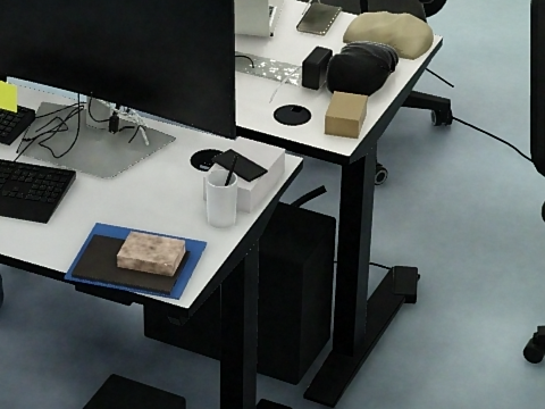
Camera-to-spot at [320, 64] range?
About 4.49 meters from the camera.

need distance the dark notebook at [100, 263] to the mottled brown block at [134, 252]
About 0.08 meters.

Looking at this photo, what's the depth of the mottled brown block at [134, 252]?
Looks like 3.90 meters.

Range to the wide keyboard at [48, 190]?
Roughly 4.13 meters.

How far does the camera sit from the black bag at [346, 67]?
4.47 meters.

Can you measure the blue folder at [119, 233] to the black bag at [346, 67]?
approx 0.78 meters

Tell me how far into the scene the dark notebook at [100, 263] sits, measured from the camera.
About 3.92 meters from the camera.

What distance separates the spot at [533, 83] from the camera?
Maybe 4.57 meters.

